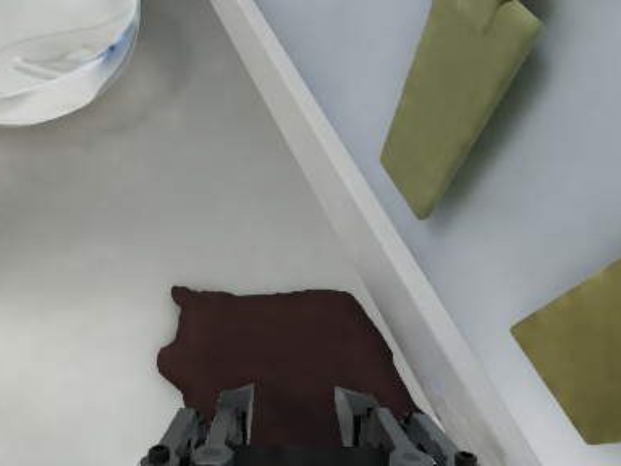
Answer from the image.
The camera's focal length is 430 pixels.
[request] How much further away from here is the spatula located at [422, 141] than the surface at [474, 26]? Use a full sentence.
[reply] The camera's distance to the spatula located at [422, 141] is greater than its distance to the surface at [474, 26] by 41 millimeters.
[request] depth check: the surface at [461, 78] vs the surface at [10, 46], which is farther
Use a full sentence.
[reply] In this photo, of the surface at [461, 78] and the surface at [10, 46], the more distant one is the surface at [10, 46].
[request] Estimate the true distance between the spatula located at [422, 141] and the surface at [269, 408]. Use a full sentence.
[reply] A straight line from the spatula located at [422, 141] to the surface at [269, 408] would be 158 millimeters long.
